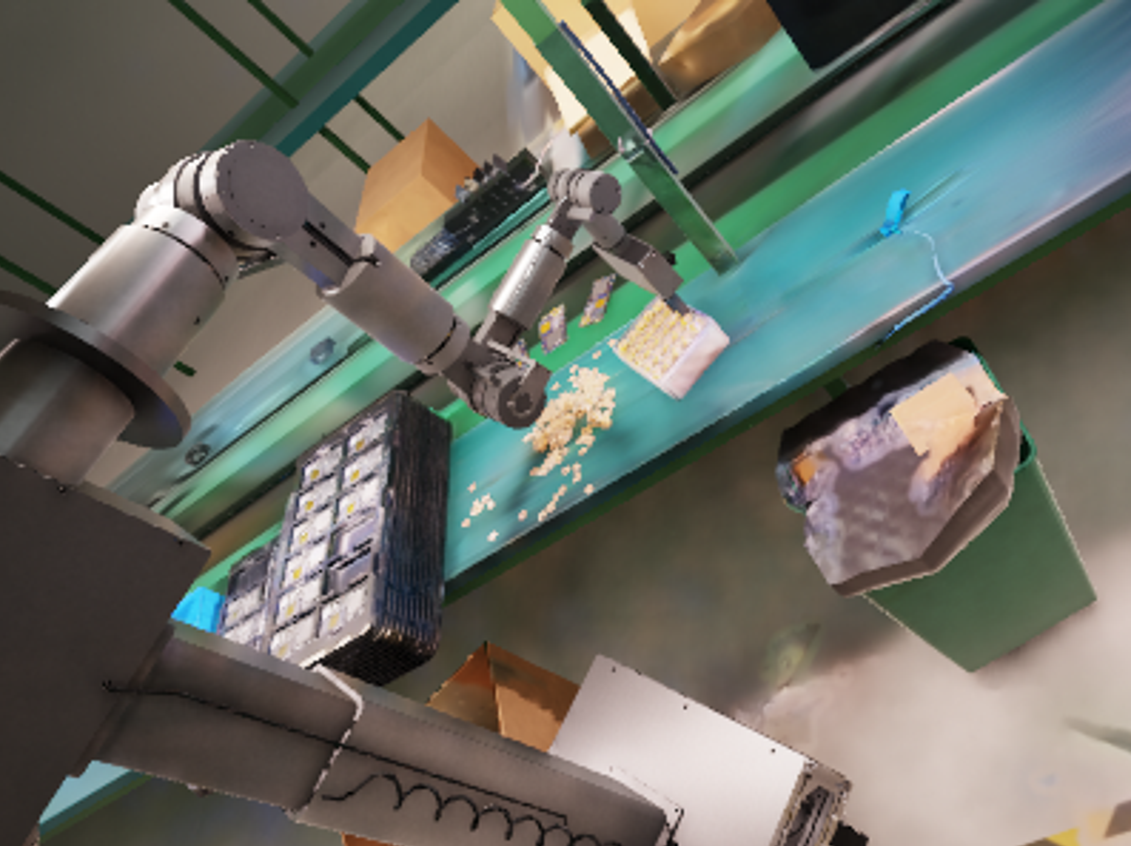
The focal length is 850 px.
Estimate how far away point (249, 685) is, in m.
0.92
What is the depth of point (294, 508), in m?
1.80
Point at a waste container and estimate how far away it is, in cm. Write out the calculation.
Location: (941, 499)
Endpoints: (805, 535), (1013, 402)
Apparent size = sqrt((1013 - 805)^2 + (535 - 402)^2) = 247 px
Real size ≈ 35.7 cm
Distance from the camera = focal length * real size / apparent size = 850 * 35.7 / 247 = 122.9 cm
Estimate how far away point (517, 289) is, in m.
1.21
